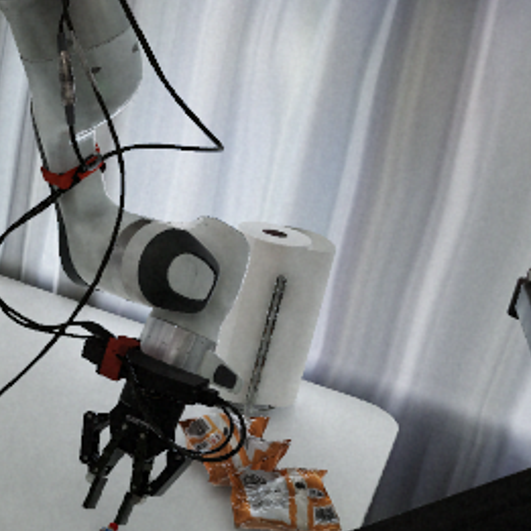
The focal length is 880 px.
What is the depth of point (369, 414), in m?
1.51
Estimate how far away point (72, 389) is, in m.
1.35
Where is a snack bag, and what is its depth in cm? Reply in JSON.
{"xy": [296, 505], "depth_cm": 111.2}
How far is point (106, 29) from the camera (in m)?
0.79
